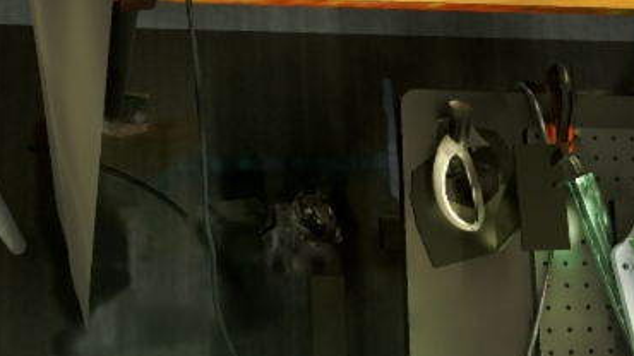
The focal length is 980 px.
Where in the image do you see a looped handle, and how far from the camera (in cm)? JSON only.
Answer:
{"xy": [456, 144], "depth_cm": 111.9}

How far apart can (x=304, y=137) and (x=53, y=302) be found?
0.576 meters

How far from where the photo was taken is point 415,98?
1159 millimetres

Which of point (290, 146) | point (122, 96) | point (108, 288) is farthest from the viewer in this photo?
point (290, 146)

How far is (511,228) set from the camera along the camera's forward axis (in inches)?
43.70

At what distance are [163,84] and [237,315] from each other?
1.565 feet

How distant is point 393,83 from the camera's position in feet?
6.782

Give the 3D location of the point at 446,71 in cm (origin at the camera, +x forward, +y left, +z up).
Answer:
(210.0, -27.8, 23.0)

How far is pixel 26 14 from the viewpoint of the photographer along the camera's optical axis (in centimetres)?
192.0

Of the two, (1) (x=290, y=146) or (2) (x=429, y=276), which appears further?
(1) (x=290, y=146)

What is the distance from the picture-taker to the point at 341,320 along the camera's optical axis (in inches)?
73.00

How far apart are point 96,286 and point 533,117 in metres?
0.993

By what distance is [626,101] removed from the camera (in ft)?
4.009

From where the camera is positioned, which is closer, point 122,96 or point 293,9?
point 122,96

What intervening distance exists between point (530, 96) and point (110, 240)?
98.4cm

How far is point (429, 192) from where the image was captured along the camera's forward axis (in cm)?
113.7

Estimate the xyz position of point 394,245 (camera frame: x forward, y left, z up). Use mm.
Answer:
(1899, -151, -130)

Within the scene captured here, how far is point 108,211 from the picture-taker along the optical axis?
74.48 inches
